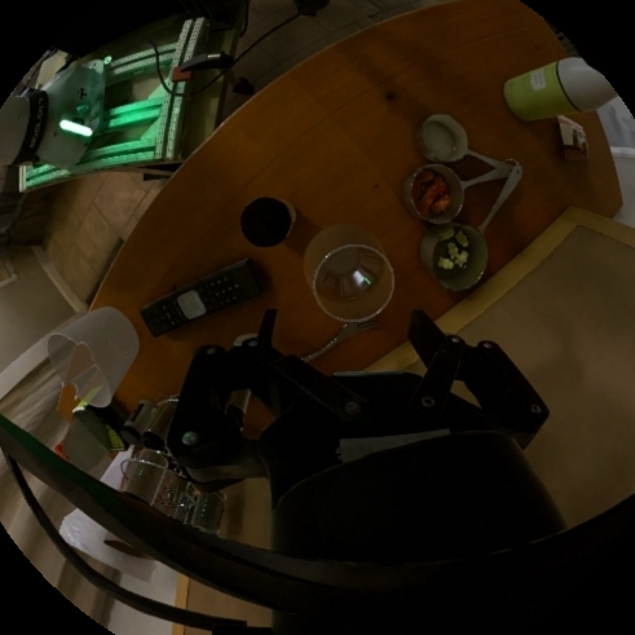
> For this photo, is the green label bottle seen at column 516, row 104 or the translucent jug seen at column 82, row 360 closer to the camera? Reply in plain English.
Out of the green label bottle seen at column 516, row 104 and the translucent jug seen at column 82, row 360, closest to the camera is the green label bottle.
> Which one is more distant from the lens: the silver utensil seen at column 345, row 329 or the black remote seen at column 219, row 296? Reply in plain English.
In terms of distance to the camera, between the silver utensil seen at column 345, row 329 and the black remote seen at column 219, row 296 the larger belongs to the silver utensil.
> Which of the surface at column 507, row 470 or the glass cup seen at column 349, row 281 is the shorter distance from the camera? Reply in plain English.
When the surface at column 507, row 470 and the glass cup seen at column 349, row 281 are compared by distance to the camera, the closer is the surface at column 507, row 470.
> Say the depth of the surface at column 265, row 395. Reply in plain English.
In camera coordinates, the surface at column 265, row 395 has a depth of 12 centimeters.
